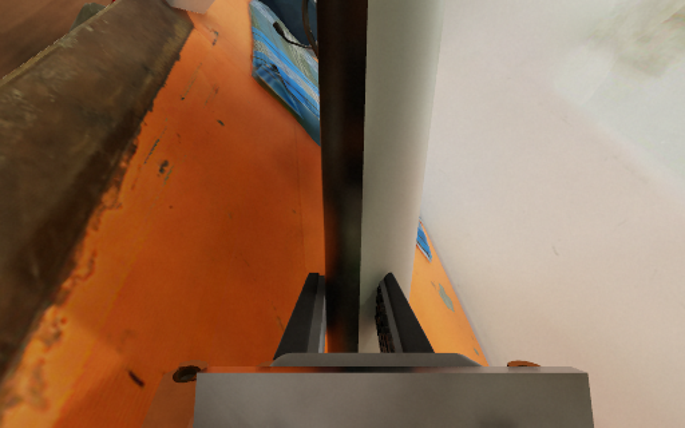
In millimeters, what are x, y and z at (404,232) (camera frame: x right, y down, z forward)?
(26, 8, 158)

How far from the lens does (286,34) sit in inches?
37.82

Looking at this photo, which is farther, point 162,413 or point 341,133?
point 341,133

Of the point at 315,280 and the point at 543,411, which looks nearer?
the point at 543,411

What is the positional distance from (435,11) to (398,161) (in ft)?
0.160

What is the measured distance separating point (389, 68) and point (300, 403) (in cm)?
9.8

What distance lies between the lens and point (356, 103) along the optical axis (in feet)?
0.326

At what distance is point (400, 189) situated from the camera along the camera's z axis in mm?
140

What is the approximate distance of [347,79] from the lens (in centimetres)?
9.6

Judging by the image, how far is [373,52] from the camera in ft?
0.315

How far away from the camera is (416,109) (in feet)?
0.431

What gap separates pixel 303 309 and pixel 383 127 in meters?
0.063

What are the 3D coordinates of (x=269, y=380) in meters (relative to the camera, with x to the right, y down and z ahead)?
(-0.005, 0.011, 0.026)

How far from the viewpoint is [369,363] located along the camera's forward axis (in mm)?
37

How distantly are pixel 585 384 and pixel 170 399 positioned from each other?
7.7 centimetres

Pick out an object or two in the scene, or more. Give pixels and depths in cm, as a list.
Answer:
- thin curved cable (305, 6): 32.6 cm

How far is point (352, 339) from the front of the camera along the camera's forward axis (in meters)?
0.146

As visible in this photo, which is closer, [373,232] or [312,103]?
[373,232]
